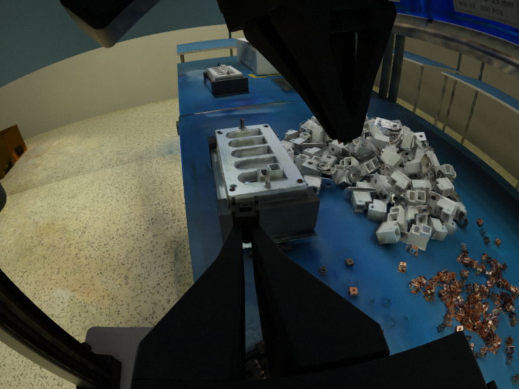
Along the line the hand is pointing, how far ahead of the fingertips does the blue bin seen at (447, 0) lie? Something like 243 millimeters.
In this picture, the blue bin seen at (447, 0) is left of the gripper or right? Right.
